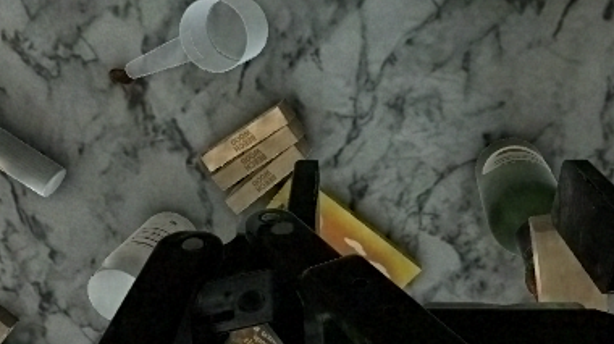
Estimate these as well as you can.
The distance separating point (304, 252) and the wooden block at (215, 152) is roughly thirty-two centimetres.
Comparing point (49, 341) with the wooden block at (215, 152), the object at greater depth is point (49, 341).
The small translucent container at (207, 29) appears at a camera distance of forty-one centimetres.
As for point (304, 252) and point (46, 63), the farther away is point (46, 63).
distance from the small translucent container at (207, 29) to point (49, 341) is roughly thirty-six centimetres
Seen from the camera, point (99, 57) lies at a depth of forty-four centimetres.
